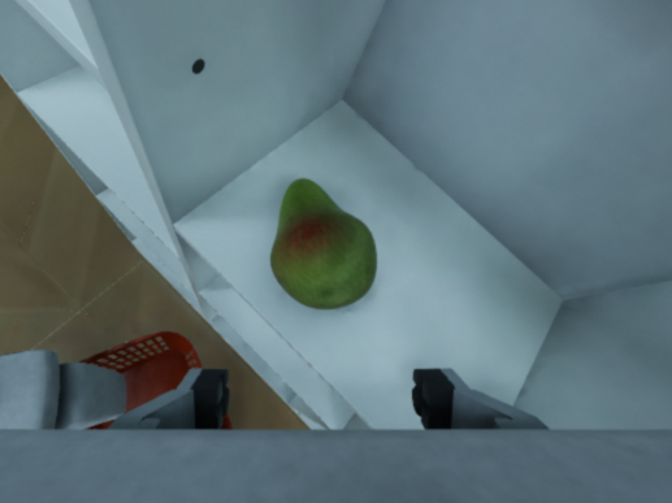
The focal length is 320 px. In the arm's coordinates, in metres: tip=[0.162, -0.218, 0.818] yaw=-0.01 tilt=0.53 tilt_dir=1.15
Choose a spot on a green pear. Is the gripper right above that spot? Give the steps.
Green pear: pixel (333, 252)
Where the gripper would land: (239, 365)
Error right in the image ~ 0.013 m
Error up in the image ~ 0.063 m
Image right, in the arm's axes = (cos(yaw), sin(yaw)) = (cos(-0.01), sin(-0.01)) = (1.000, -0.010)
Image up, in the arm's axes = (-sin(yaw), cos(yaw)) = (0.010, 1.000)
Move = error right * image right + error up * image up = 0.013 * (1.000, -0.010) + 0.063 * (0.010, 1.000) = (0.014, 0.063) m
Target = tip + move = (0.162, -0.218) + (0.014, 0.063) = (0.176, -0.155) m
Length of the move = sqrt(0.014**2 + 0.063**2) = 0.065 m
Lined up (within 0.02 m)? 0.065 >= 0.02, so no
